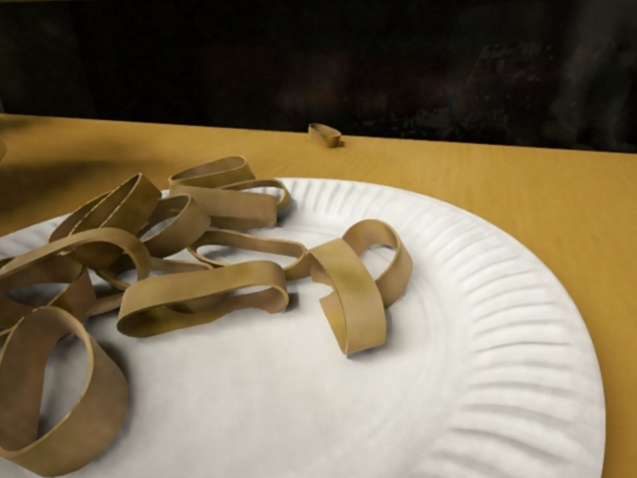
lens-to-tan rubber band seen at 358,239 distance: 180 mm
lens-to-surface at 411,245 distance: 181 mm
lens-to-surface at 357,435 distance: 102 mm
